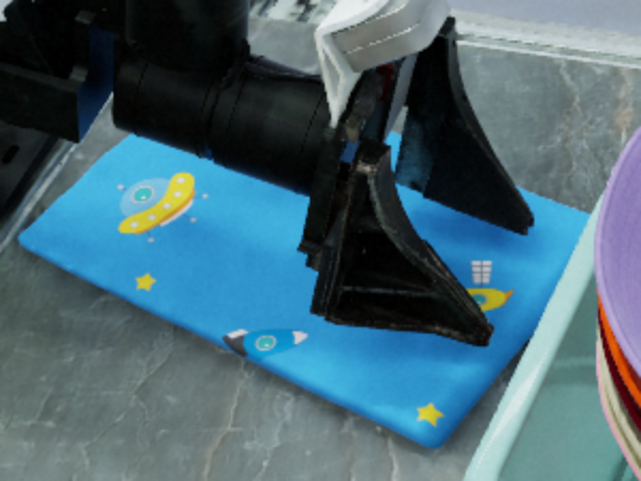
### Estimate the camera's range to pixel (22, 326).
about 82.5 centimeters

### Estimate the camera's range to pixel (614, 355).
about 45.5 centimeters

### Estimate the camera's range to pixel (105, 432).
about 76.2 centimeters

